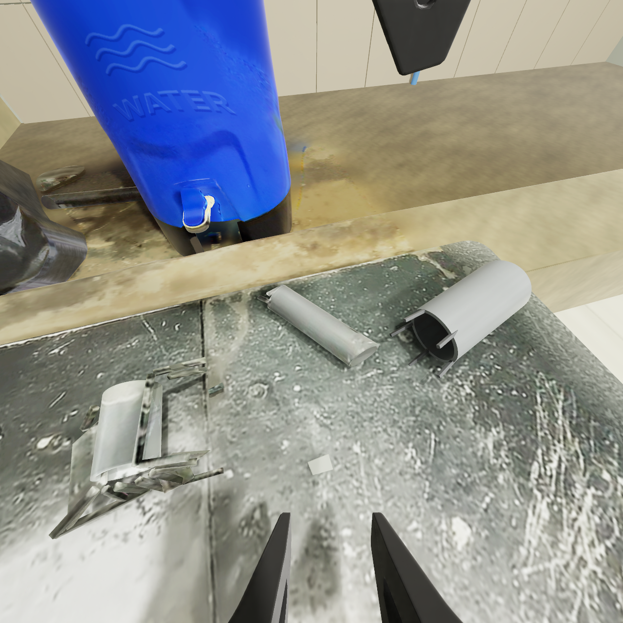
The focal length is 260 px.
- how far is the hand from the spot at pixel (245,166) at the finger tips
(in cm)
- 39.1 cm
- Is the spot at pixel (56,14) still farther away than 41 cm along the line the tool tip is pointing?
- No
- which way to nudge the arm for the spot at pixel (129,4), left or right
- Left
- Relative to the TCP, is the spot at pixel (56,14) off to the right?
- No
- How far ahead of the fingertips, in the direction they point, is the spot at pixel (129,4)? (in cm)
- 19.9 cm
